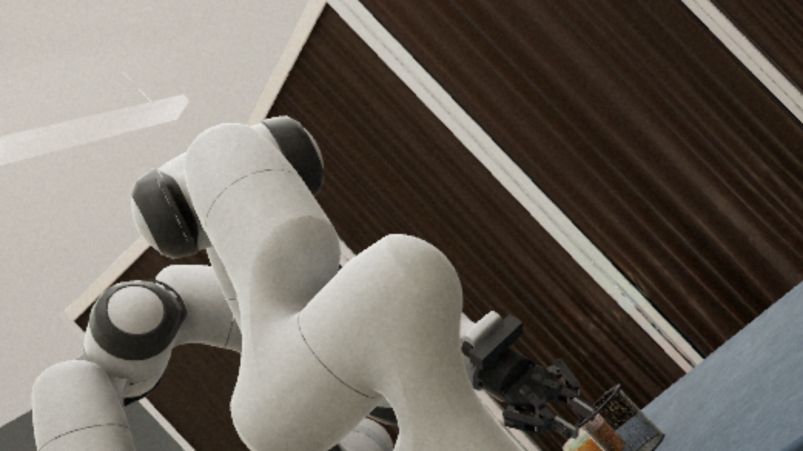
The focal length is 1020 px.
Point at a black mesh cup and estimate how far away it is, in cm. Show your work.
Pixel: (624, 436)
Edge pixels: (602, 449), (641, 410)
Apparent size = sqrt((641 - 602)^2 + (449 - 410)^2) = 55 px
Physical size ≈ 7.8 cm
Distance = focal length * physical size / apparent size = 1020 * 7.8 / 55 = 144.7 cm
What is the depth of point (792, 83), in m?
1.871
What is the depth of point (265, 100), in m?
2.215
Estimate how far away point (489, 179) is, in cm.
198.7
